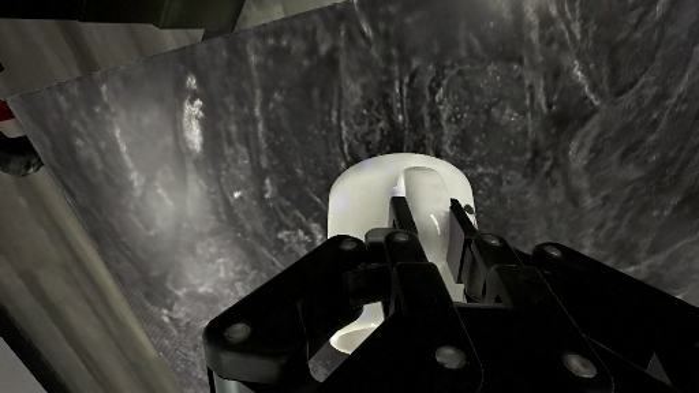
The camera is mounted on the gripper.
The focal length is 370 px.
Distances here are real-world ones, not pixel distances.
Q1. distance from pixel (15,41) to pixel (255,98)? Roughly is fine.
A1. Best guess: 139 cm.

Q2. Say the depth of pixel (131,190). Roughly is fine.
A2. The camera is 30 cm from pixel (131,190).

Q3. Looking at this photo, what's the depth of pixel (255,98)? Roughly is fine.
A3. Close to 27 cm.

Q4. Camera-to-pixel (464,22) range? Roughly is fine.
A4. Around 25 cm.

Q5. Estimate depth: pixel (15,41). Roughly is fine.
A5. The depth is 117 cm.

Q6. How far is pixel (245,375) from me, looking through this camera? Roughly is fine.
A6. About 8 cm from the camera.

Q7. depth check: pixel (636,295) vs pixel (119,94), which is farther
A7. Pixel (119,94), it's more distant.

